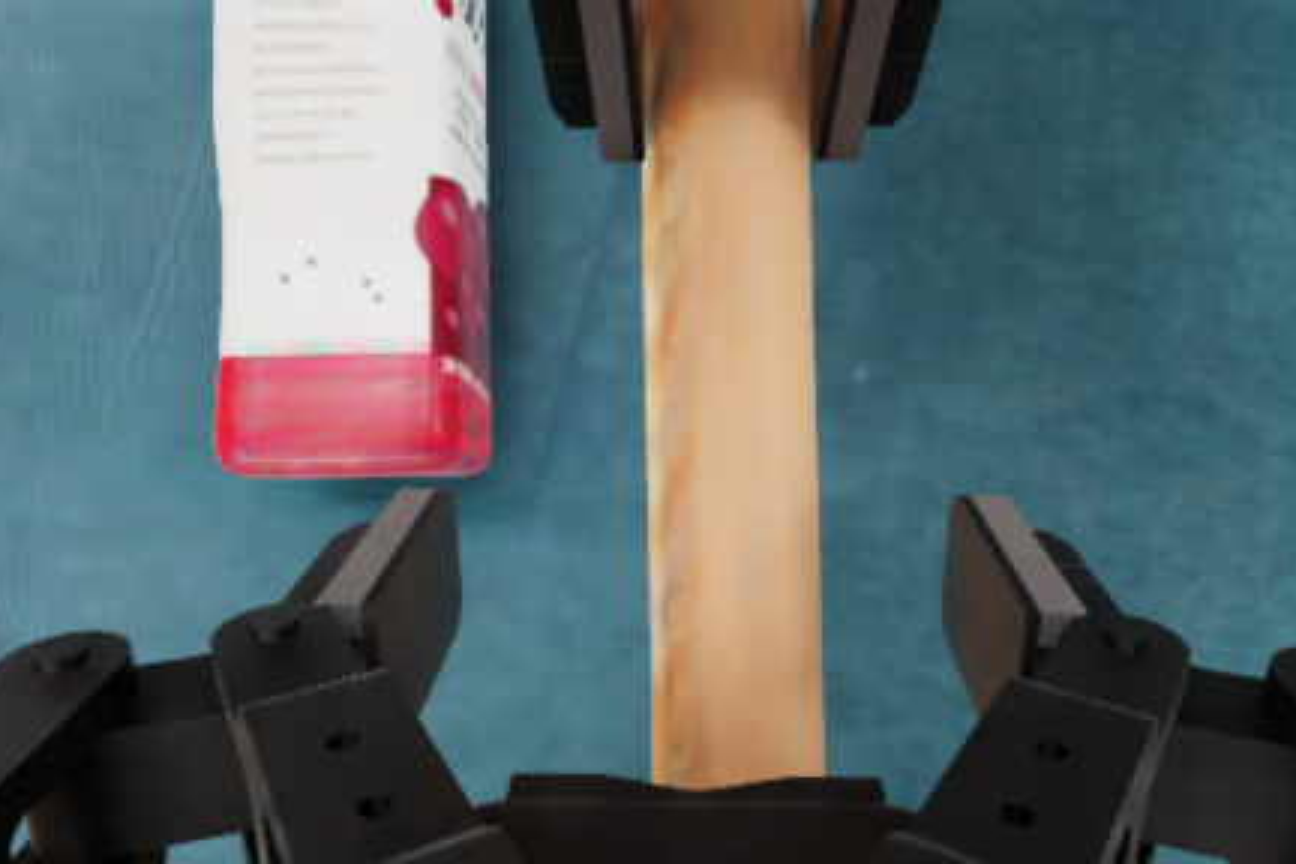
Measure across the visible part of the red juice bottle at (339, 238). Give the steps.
True span: about 6.5 cm
Edges: (222, 238), (485, 238)
Apparent span = 485 - 222 = 263 px
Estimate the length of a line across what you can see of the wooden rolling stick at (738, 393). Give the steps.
True span: about 2.5 cm
Edges: (645, 395), (815, 392)
Apparent span = sqrt((815 - 645)^2 + (395 - 392)^2) = 170 px
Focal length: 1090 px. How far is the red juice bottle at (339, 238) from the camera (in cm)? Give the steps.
Depth = focal length * true span / apparent span = 1090 * 6.5 / 263 = 26.9 cm
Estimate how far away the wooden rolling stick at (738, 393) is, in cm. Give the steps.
Depth = focal length * true span / apparent span = 1090 * 2.5 / 170 = 16.0 cm
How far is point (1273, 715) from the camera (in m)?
0.104
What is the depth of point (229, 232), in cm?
25.7
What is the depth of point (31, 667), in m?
0.103
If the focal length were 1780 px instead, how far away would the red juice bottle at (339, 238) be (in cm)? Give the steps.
Depth = focal length * true span / apparent span = 1780 * 6.5 / 263 = 44.0 cm
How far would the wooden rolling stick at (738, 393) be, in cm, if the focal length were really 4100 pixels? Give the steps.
Depth = focal length * true span / apparent span = 4100 * 2.5 / 170 = 60.3 cm
